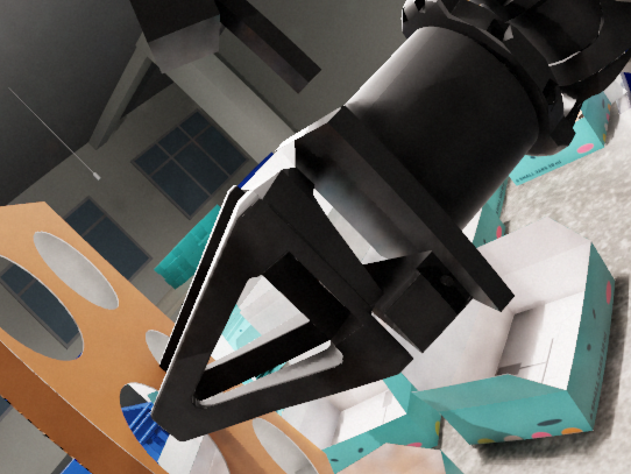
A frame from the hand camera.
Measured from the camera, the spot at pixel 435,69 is 14.7 centimeters away.
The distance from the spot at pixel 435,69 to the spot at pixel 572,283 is 49.5 centimeters.
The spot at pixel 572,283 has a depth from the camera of 55.3 centimeters.
